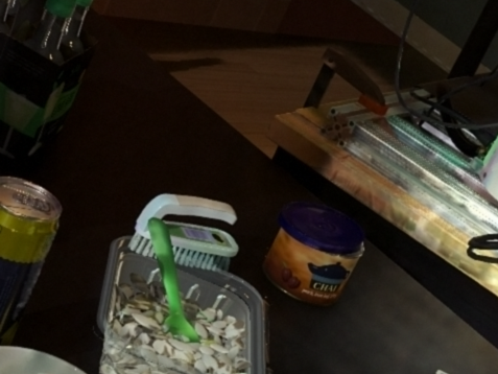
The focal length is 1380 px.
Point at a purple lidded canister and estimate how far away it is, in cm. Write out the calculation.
Location: (318, 230)
Opposite edges: (280, 211), (363, 244)
Size in pixels = sqrt((363 - 280)^2 + (244 - 211)^2) = 89 px
Actual size: about 8.8 cm
Depth = focal length * actual size / size in pixels = 1380 * 8.8 / 89 = 136.4 cm
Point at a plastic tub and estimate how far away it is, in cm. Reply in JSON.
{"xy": [137, 251], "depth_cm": 118.1}
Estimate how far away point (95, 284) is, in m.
1.224
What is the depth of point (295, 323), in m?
1.339
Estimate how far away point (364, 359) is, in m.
1.343
